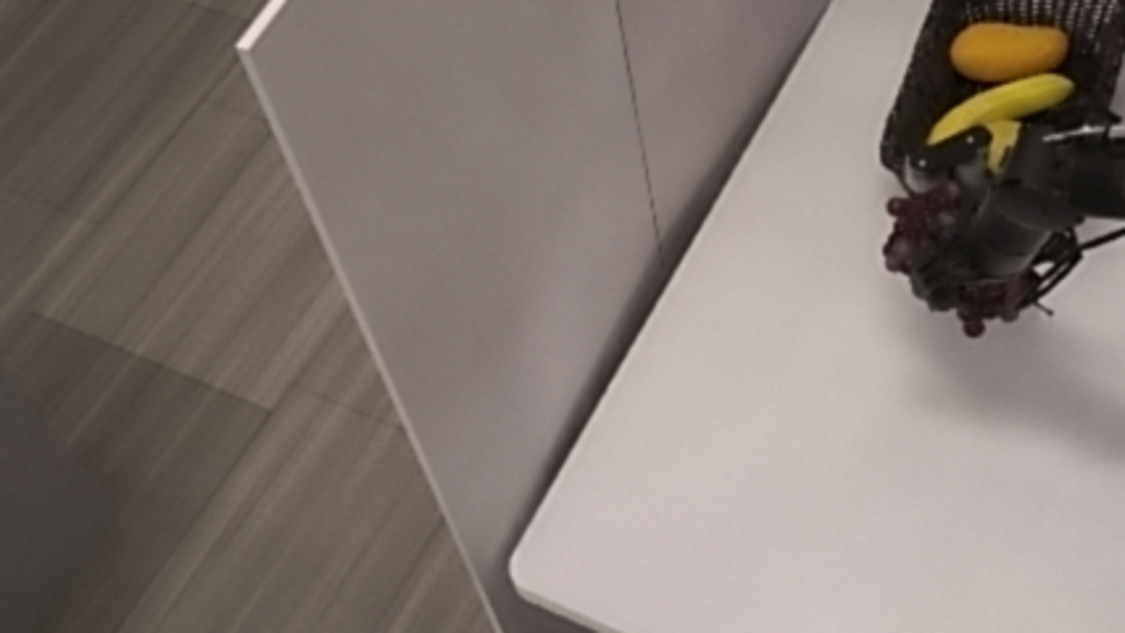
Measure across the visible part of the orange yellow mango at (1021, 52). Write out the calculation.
True size: about 11.7 cm
Edge pixels: (951, 52), (1066, 52)
Size in the image = 1066 - 951 = 115 px
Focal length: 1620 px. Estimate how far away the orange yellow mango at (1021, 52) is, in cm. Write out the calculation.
Depth = focal length * true size / size in the image = 1620 * 11.7 / 115 = 164.8 cm
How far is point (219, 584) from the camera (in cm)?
232.7
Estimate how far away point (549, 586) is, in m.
1.419
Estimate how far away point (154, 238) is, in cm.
272.8
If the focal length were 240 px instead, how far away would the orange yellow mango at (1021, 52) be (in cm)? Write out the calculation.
Depth = focal length * true size / size in the image = 240 * 11.7 / 115 = 24.4 cm
